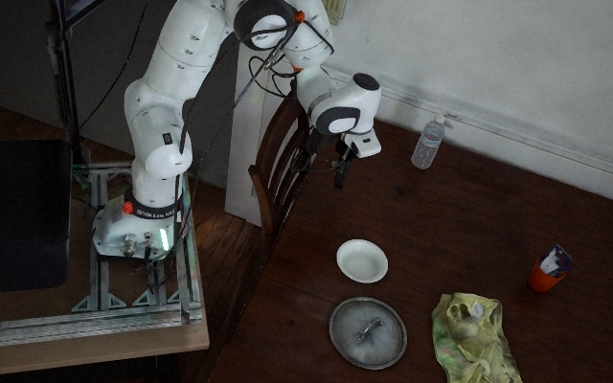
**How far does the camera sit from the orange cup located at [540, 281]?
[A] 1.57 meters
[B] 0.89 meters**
[A]

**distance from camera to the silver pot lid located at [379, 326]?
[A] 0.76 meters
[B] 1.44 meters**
[B]

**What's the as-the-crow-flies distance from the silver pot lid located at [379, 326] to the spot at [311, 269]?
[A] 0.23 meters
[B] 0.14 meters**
[A]

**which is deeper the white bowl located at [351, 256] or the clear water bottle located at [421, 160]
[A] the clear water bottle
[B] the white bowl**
[A]

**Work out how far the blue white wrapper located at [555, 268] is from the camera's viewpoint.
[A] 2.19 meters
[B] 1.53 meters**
[B]

